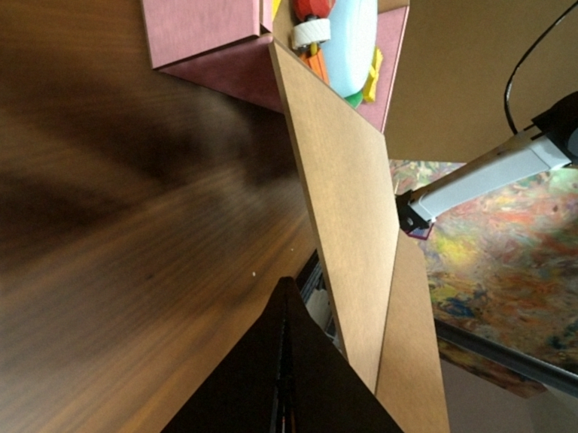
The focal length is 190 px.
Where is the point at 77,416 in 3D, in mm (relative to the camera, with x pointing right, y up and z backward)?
(-111, -106, -98)

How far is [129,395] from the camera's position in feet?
0.389

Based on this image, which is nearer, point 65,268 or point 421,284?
point 65,268

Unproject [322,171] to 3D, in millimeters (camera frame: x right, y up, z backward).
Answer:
(14, 20, -80)

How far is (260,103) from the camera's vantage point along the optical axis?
0.146 meters

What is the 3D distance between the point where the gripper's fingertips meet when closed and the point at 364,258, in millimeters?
55

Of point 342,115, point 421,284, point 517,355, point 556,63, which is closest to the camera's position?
point 342,115

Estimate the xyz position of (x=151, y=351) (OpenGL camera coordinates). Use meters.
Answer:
(-0.092, -0.091, -0.125)

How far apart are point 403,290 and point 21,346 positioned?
10.08 inches

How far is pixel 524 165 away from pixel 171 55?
44.8cm

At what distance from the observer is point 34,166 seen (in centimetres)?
6.9

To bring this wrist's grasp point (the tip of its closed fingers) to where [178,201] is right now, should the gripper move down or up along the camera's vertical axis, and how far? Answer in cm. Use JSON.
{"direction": "up", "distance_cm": 4.6}

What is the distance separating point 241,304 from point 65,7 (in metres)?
0.218

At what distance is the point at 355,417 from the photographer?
0.031 m

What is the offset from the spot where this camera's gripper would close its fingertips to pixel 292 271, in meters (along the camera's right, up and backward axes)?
(0.007, -0.050, -0.199)

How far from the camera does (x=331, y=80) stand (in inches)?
7.80

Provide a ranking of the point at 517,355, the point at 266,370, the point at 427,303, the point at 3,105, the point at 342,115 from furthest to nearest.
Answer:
1. the point at 517,355
2. the point at 427,303
3. the point at 342,115
4. the point at 3,105
5. the point at 266,370

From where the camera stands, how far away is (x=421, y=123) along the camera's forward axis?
76.9 centimetres

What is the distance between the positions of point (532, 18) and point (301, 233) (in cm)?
92.0

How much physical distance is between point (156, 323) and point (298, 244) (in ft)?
0.656

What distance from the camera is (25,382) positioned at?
7.9 centimetres

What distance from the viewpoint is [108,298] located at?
0.321 feet

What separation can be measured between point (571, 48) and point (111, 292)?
1.102 m

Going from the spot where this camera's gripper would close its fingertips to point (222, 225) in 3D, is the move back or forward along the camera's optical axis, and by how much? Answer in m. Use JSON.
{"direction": "forward", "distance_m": 0.056}

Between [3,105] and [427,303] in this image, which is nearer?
[3,105]

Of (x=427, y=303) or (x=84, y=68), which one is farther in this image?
(x=427, y=303)

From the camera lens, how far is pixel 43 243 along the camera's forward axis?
7.5 centimetres
